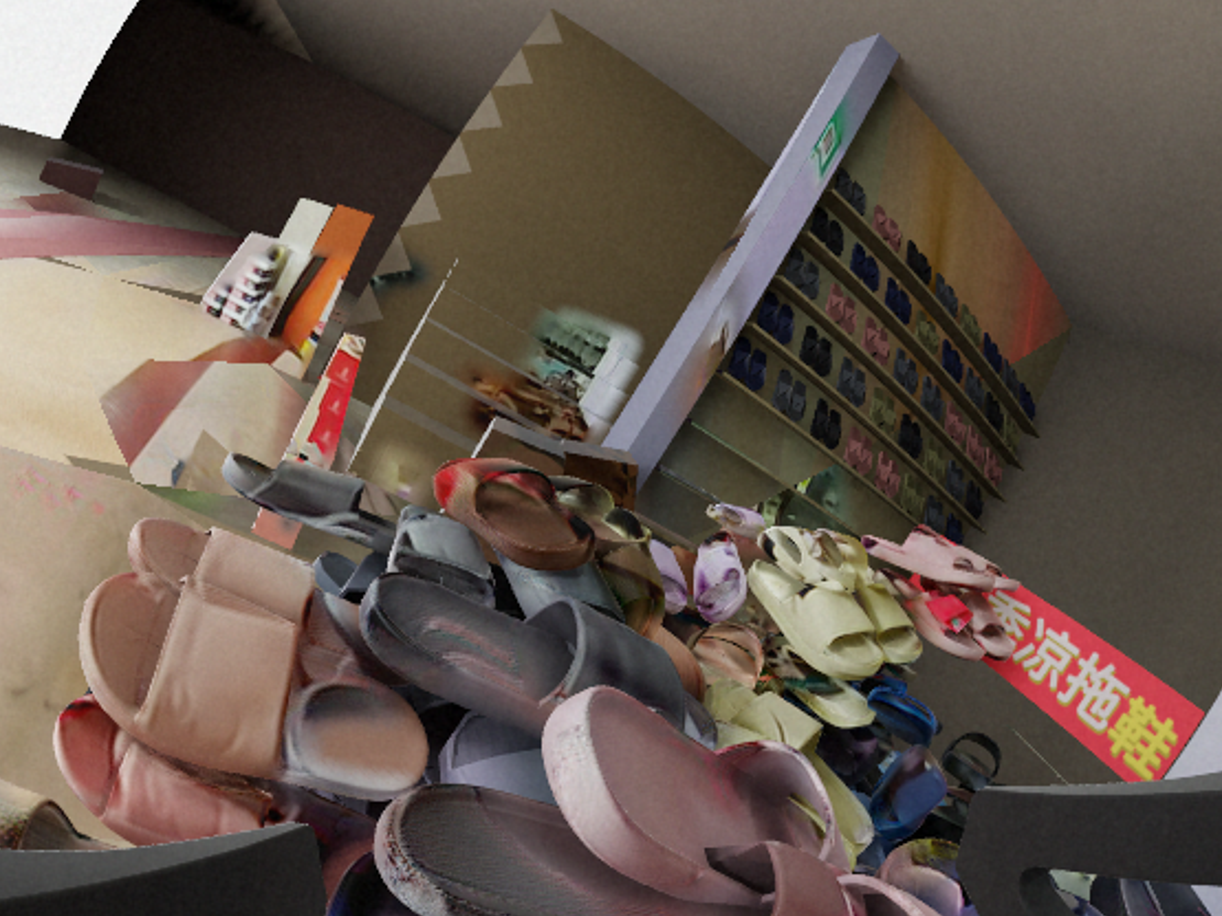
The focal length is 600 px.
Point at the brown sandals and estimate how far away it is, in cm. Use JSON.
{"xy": [489, 500], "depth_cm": 63.2}
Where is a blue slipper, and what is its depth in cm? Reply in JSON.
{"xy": [901, 780], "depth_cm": 53.7}
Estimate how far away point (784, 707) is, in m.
0.54
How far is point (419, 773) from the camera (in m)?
0.34
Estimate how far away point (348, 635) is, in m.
0.39
